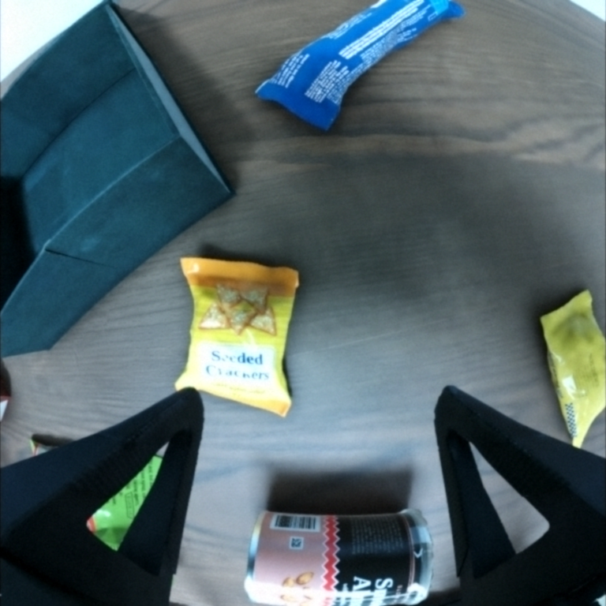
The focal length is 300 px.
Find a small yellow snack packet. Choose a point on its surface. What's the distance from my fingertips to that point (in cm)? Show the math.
Where the fingertips would meet: pixel (319, 405), depth ≈ 9.2 cm
Small yellow snack packet: pixel (223, 325), depth ≈ 14.3 cm
Forward = object depth - fingertip depth = 14.3 - 9.2 = 5.1 cm
Right of the fingertips ≈ -4.5 cm
Down from the fingertips ≈ -2.2 cm
Total distance = √(forward² + right² + down²) = √(5.1² + (-4.5)² + (-2.2)²) = 7.1 cm
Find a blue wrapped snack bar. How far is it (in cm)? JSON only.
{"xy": [323, 80], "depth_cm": 14.2}
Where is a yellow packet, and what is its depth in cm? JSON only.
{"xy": [570, 372], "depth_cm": 14.2}
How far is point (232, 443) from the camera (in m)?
0.172
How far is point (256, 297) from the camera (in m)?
0.150
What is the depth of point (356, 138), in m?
0.167
